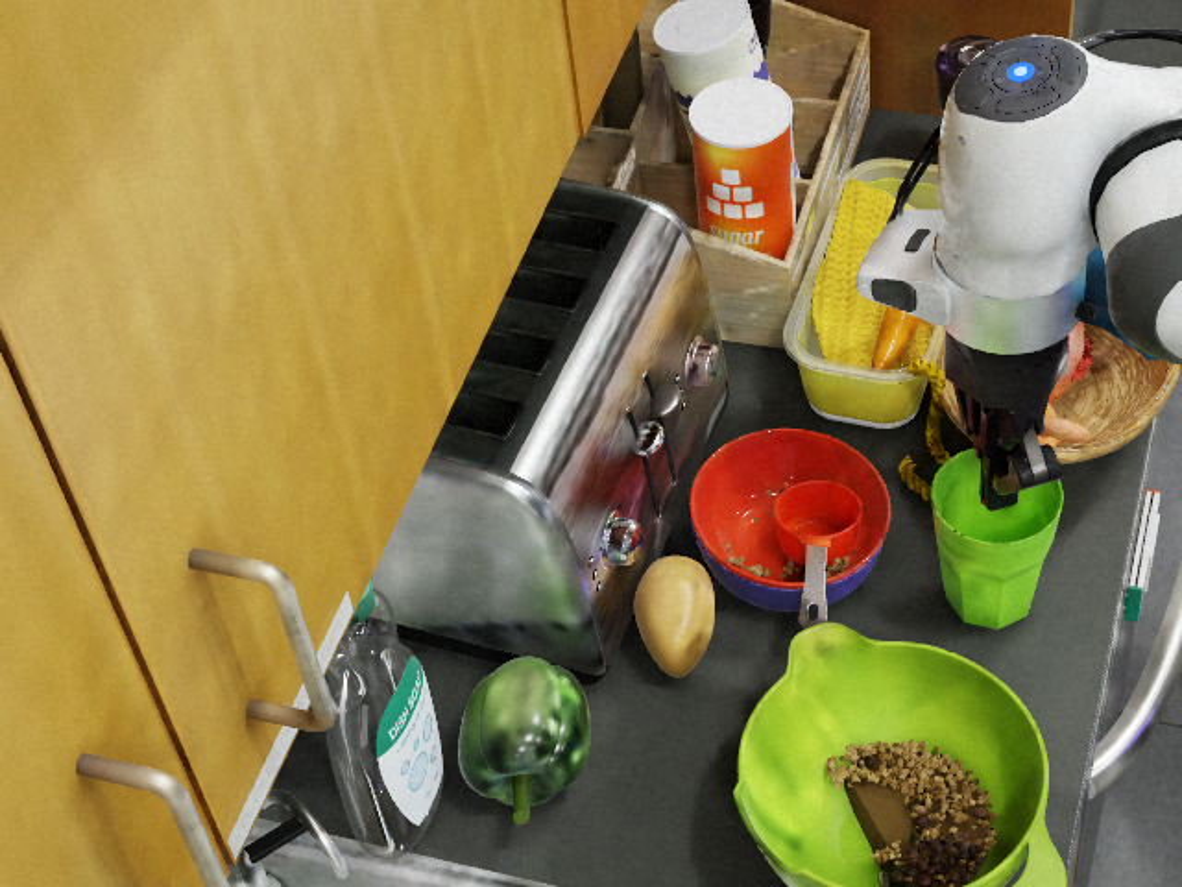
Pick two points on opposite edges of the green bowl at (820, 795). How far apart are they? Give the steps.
Actual size: about 18.9 cm
Opposite edges: (738, 754), (1047, 754)
Apparent size = 1047 - 738 = 309 px
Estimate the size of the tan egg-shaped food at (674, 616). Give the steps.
Actual size: about 8.2 cm
Opposite edges: (674, 556), (674, 675)
Apparent size = 675 - 556 = 119 px
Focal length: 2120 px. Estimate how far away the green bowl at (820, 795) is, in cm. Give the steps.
Depth = focal length * actual size / apparent size = 2120 * 18.9 / 309 = 129.7 cm
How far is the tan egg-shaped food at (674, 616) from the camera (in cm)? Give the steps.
Depth = focal length * actual size / apparent size = 2120 * 8.2 / 119 = 146.1 cm
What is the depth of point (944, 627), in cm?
146.4
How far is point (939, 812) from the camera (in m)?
1.334
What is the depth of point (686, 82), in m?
1.630
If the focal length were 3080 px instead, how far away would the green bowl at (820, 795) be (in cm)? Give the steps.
Depth = focal length * actual size / apparent size = 3080 * 18.9 / 309 = 188.4 cm
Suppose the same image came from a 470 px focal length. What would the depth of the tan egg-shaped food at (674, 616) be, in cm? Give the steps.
Depth = focal length * actual size / apparent size = 470 * 8.2 / 119 = 32.4 cm
